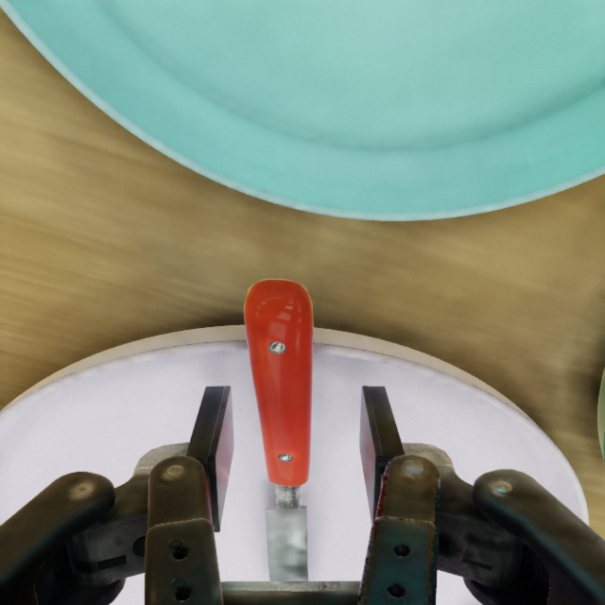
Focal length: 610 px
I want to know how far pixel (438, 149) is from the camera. ~15.3 cm.
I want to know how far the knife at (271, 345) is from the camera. ~15.1 cm.
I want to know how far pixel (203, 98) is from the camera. ~14.5 cm.
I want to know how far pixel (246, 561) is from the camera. ~26.8 cm.
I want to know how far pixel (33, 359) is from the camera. ~20.0 cm.
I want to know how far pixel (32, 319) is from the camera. ~19.0 cm.
